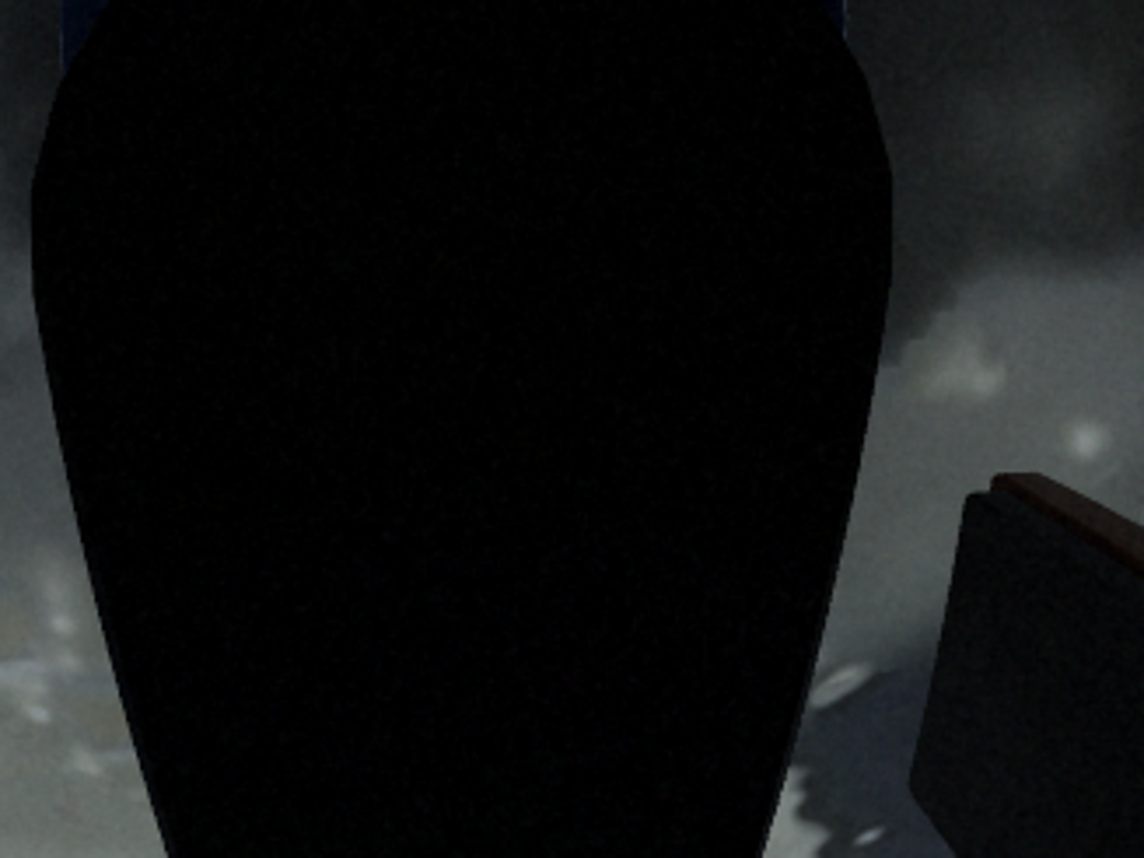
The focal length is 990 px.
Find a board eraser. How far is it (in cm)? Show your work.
Location: (505, 492)
Edge pixels: (59, 444), (863, 444)
Apparent size = 863 - 59 = 804 px
Actual size: about 5.6 cm
Depth = focal length * actual size / apparent size = 990 * 5.6 / 804 = 6.9 cm
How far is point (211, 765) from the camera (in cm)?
7.7
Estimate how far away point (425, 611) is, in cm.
7.1
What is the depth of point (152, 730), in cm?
7.5
